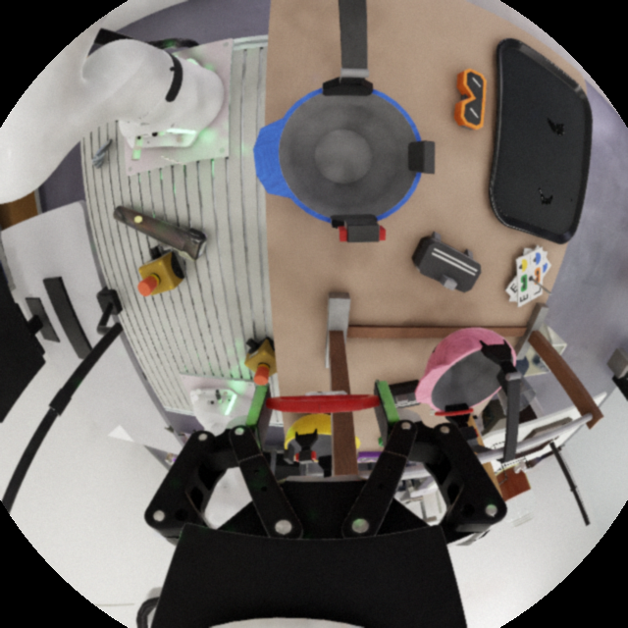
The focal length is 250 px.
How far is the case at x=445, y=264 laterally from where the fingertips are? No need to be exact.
right by 18 cm
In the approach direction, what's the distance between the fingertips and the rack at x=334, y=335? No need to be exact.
23 cm
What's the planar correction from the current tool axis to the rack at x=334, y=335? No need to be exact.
right by 2 cm, then down by 7 cm
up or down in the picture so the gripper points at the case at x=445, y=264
up
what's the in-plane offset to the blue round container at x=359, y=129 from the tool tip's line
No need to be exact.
right by 5 cm, then up by 23 cm
